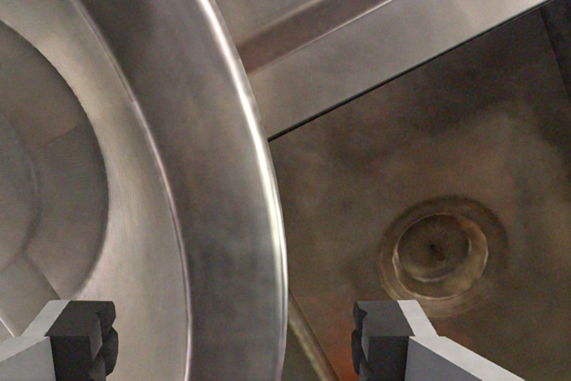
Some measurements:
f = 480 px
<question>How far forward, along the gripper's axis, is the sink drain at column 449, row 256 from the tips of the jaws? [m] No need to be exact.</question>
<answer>~0.31 m.</answer>
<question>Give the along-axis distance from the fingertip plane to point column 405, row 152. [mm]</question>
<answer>~282 mm.</answer>
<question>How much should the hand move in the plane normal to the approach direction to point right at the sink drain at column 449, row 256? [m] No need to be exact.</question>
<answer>Right 0.18 m and down 0.13 m.</answer>
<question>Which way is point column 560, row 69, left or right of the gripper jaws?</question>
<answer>Right.</answer>
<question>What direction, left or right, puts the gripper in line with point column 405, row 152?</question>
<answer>Right.</answer>
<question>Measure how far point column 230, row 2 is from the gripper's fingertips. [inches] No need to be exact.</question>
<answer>~5 in.</answer>
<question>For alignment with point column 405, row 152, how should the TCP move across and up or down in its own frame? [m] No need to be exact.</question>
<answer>Right 0.13 m and down 0.02 m.</answer>
